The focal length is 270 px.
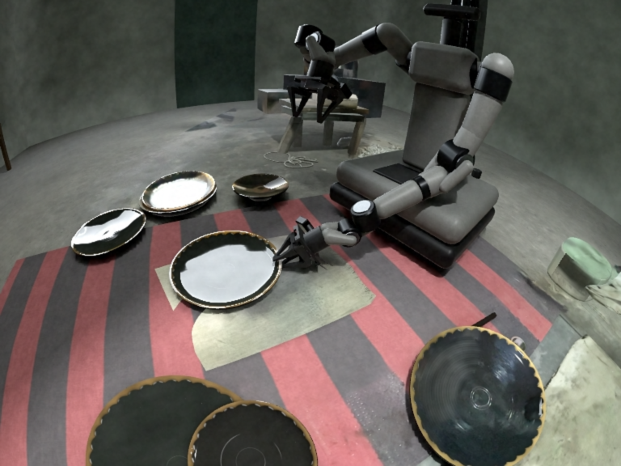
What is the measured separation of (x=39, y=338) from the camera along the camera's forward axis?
0.400 metres

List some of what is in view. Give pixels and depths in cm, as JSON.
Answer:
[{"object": "pale green cylinder", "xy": [576, 273], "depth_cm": 60.5}, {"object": "gold rimmed plate", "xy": [220, 278], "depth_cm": 65.3}, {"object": "black plate", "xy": [478, 373], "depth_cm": 45.4}, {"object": "shiny plate", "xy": [192, 192], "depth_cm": 100.9}, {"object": "small plate", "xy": [262, 182], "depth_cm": 106.7}]

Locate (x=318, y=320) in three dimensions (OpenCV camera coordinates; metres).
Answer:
(0.017, 0.195, 0.578)

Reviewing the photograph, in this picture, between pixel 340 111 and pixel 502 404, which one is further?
pixel 340 111

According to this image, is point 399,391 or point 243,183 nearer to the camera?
point 399,391

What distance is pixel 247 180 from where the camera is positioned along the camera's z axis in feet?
3.461

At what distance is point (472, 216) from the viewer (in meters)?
0.656

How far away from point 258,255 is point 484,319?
63.7 cm

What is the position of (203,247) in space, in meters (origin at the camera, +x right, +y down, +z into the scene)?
(-0.310, 0.043, 0.741)

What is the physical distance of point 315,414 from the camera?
1.323 ft

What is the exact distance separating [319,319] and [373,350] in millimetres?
137

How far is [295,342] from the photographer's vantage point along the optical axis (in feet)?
1.742

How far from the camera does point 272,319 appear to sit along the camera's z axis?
57.1 cm

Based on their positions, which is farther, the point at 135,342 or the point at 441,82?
the point at 441,82

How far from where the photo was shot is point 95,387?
1.192 ft

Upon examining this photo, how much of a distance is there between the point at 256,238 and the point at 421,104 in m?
0.645

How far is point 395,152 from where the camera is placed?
101.5 cm

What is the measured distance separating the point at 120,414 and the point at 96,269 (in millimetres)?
487
